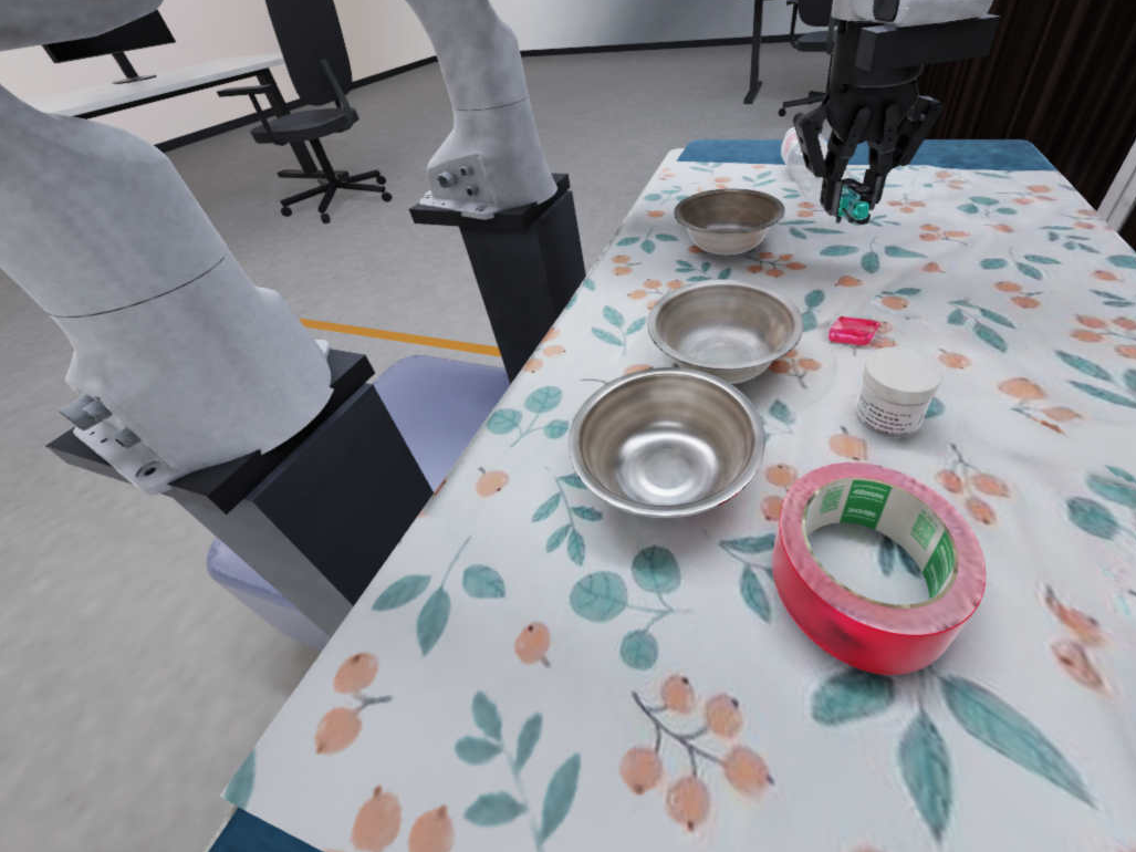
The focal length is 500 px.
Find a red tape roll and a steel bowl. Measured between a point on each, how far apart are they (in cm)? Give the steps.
Red tape roll: at (895, 640), depth ≈ 23.7 cm
Steel bowl: at (736, 326), depth ≈ 49.5 cm
Gap in the image plane ≈ 16.7 cm
Depth gap = 49.5 - 23.7 = 25.8 cm
Distance = √(gap in the image plane² + depth gap²) = √(16.7² + 25.8²) = 30.7 cm
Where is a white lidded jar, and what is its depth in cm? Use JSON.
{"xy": [878, 412], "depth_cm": 37.1}
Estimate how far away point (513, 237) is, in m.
0.776
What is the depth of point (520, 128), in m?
0.712
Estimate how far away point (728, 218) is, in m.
0.676
